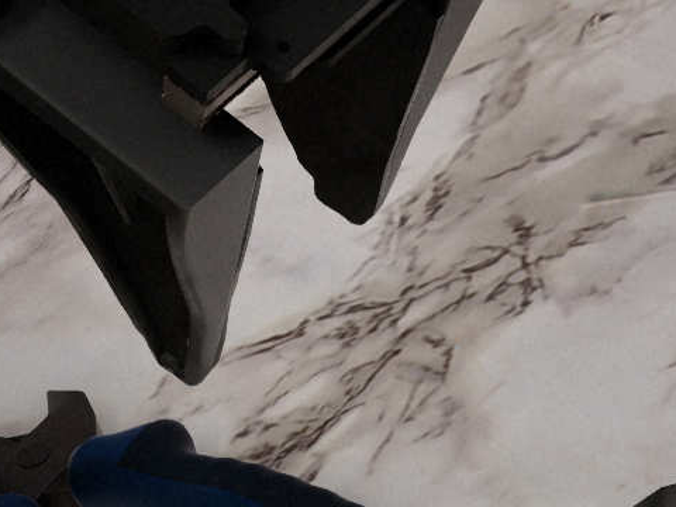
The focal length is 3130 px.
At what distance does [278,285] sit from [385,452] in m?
0.077

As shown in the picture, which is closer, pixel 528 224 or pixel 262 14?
pixel 262 14

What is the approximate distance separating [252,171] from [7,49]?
4.7cm

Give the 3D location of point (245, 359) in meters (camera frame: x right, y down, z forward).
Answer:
(-0.022, 0.025, 0.734)

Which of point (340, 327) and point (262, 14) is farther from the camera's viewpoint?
point (340, 327)

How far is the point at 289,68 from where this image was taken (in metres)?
0.526

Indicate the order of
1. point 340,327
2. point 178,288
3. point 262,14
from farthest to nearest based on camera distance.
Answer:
point 340,327, point 178,288, point 262,14

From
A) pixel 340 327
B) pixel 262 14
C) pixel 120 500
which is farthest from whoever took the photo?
pixel 340 327

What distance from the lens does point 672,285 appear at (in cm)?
70.7

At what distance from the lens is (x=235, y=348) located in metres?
0.739

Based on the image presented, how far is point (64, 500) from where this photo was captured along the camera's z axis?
698mm

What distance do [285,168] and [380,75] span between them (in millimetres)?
201

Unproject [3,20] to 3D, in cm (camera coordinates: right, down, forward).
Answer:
(-5.8, -4.0, 54.3)

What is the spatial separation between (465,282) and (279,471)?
0.069m

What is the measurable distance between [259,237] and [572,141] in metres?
0.080

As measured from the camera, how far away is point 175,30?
520 millimetres

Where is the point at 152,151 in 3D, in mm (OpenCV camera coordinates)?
(-32, -17, 532)

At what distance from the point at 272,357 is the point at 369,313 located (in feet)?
0.082

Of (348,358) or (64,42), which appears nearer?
(64,42)

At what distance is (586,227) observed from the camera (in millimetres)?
734

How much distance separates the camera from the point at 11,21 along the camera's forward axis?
543 mm

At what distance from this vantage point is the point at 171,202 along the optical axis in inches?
20.79

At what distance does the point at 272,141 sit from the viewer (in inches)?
31.69
